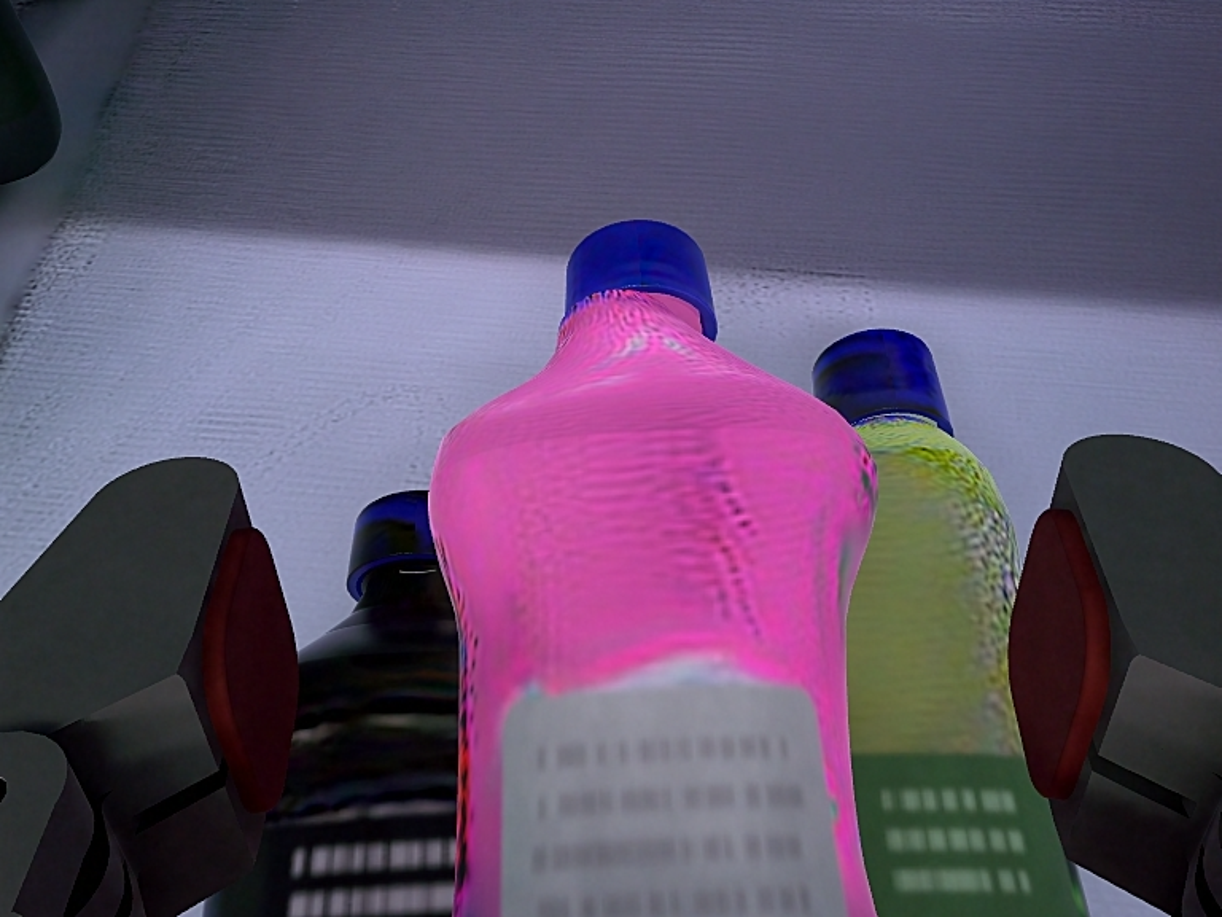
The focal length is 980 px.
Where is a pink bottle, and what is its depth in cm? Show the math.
Location: (686, 596)
Edges: (451, 603), (849, 603)
Span in pixels = 849 − 451 = 398 px
Actual span ≈ 6.4 cm
Distance from the camera = focal length × actual span / span in pixels = 980 × 6.4 / 398 = 15.8 cm
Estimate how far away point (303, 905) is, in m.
0.160
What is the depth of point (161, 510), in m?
0.127
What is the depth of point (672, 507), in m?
0.155
